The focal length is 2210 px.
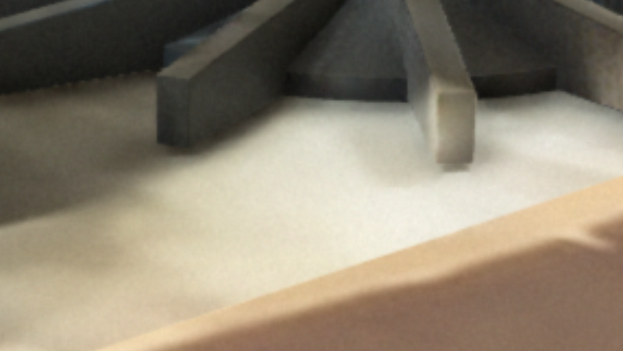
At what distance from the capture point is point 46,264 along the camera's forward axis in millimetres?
176

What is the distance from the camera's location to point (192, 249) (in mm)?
179

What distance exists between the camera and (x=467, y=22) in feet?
0.75

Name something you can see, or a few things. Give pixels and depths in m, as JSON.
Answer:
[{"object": "black fan impeller", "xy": [227, 46], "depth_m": 0.209}]

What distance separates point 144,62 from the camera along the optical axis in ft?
0.75

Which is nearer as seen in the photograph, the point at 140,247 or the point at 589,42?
the point at 140,247

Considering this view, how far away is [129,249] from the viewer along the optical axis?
17.9 cm

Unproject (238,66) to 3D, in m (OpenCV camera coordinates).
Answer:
(-0.007, -0.010, 0.211)

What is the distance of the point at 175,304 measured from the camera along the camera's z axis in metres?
0.17

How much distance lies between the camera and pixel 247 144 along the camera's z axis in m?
0.21

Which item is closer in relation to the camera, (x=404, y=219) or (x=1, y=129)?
(x=404, y=219)

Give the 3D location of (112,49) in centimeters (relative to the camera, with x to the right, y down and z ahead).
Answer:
(-2.0, -1.3, 22.6)

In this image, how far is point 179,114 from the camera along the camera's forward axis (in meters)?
0.20

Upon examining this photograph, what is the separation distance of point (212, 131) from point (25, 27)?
0.081 ft

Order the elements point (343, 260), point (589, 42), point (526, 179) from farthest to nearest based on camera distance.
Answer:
point (589, 42) → point (526, 179) → point (343, 260)

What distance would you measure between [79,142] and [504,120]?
42mm

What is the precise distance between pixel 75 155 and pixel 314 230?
1.17 inches
